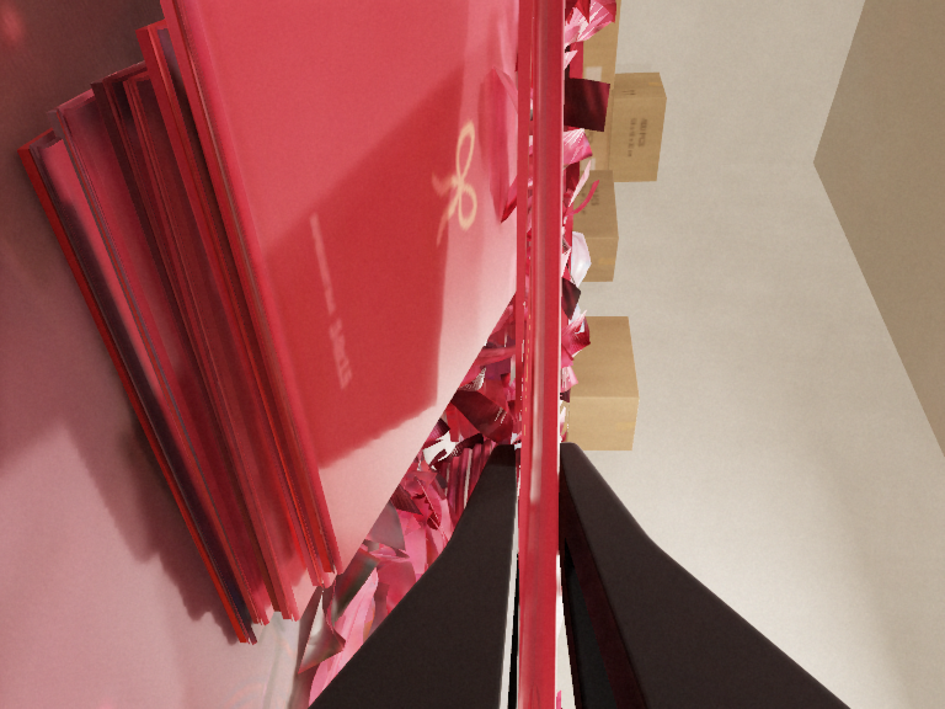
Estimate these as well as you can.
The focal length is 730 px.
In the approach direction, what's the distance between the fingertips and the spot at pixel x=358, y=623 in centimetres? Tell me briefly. About 8.3 cm, forward only.
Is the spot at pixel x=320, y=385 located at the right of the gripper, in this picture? No
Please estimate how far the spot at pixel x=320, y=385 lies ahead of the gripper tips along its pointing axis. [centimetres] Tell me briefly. Approximately 3.7 cm.
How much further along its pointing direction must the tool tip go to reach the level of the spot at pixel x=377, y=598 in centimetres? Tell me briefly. 11.8 cm.
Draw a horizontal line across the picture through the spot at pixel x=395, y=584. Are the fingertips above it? Yes.
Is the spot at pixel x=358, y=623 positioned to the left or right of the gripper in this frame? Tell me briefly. Confirmed: left.
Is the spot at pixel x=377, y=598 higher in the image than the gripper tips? No.
